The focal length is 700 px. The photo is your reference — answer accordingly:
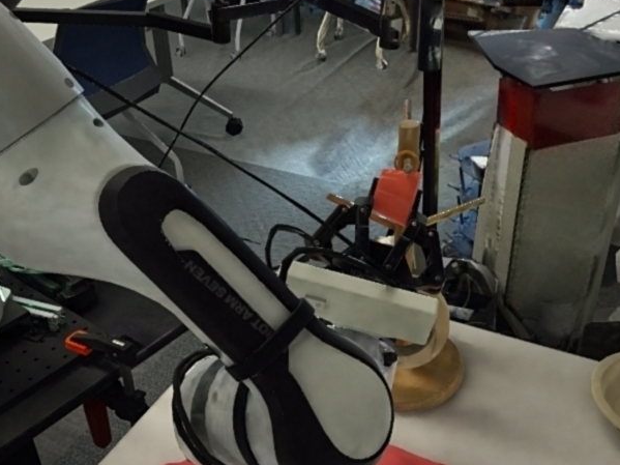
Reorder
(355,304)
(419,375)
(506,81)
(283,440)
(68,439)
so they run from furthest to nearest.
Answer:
(68,439) > (506,81) > (419,375) > (355,304) > (283,440)

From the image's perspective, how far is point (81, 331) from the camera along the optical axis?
37.47 inches

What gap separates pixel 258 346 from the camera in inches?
16.94

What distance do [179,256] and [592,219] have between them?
137.0 centimetres

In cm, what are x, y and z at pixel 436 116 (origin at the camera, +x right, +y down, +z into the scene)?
(21.3, -19.5, 116.6)

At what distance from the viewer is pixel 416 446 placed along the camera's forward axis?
81.6 centimetres

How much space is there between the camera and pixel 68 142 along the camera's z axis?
42.5 centimetres

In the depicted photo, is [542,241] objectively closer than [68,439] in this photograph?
Yes

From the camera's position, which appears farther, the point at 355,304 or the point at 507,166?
the point at 507,166

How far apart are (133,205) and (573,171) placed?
127.4cm

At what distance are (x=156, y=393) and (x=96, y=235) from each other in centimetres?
159.7

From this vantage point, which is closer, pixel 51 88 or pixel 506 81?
pixel 51 88

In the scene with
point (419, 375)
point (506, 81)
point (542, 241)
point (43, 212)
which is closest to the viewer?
point (43, 212)

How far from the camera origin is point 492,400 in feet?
2.86

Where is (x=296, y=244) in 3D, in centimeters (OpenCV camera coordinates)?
(-4.6, 4.4, 251.4)

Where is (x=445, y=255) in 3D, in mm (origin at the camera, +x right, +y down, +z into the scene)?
(443, 74, 2269)

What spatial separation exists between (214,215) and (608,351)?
1152 millimetres

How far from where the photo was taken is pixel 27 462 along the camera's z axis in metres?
0.96

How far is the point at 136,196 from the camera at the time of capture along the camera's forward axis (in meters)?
0.41

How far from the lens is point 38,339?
3.127ft

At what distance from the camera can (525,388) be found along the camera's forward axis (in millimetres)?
886

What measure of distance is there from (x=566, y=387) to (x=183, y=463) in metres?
0.48

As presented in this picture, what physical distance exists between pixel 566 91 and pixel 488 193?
30.3cm
